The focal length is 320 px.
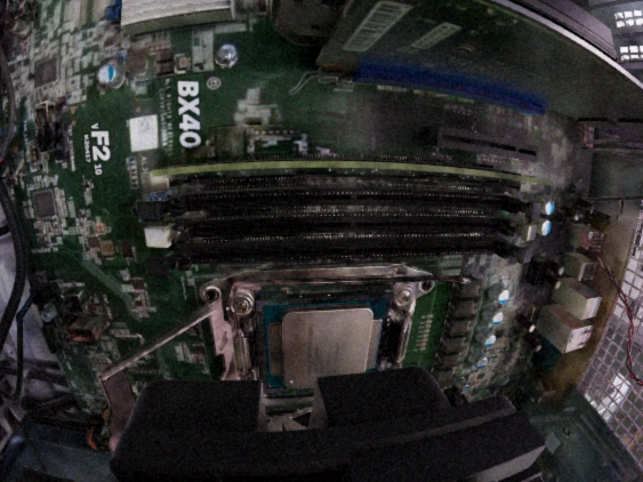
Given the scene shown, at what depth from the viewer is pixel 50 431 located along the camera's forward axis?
141mm

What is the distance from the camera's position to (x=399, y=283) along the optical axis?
13.4cm

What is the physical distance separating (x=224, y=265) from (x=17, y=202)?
0.104 metres

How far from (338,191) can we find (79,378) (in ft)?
0.542

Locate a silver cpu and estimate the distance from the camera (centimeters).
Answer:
(305, 351), 13.1 centimeters

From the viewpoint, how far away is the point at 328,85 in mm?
108

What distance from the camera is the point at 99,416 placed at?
0.444 feet

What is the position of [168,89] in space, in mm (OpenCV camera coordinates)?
(-53, -57, 98)

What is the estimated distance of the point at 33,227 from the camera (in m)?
0.100

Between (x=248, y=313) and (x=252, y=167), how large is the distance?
0.067 m

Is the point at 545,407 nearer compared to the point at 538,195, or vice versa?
the point at 538,195

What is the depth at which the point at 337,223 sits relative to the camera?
0.401 ft

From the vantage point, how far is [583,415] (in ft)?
0.423

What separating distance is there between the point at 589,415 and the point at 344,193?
0.645ft

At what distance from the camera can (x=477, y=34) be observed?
5.8 cm

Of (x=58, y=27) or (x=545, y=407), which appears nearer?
(x=58, y=27)

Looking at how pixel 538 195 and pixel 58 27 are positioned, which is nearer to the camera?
pixel 58 27

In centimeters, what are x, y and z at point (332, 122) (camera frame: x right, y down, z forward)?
(0.5, -4.4, 11.3)
